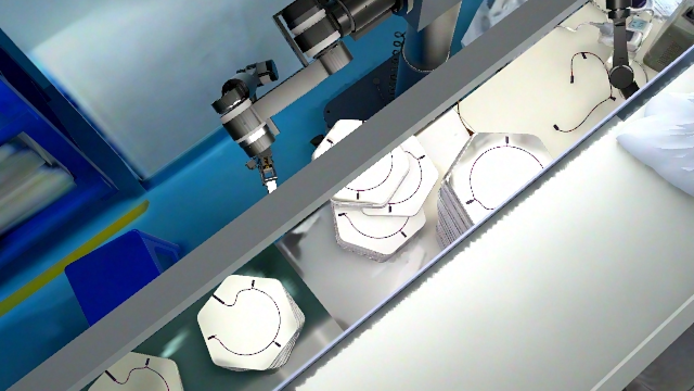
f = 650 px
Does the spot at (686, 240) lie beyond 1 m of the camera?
yes

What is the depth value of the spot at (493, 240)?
1.32 m

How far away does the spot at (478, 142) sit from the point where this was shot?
1.49 m

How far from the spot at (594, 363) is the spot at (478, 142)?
0.54 m

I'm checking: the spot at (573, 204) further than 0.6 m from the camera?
yes

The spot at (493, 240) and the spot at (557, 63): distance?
0.93 m

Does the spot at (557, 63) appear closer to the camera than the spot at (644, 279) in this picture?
no

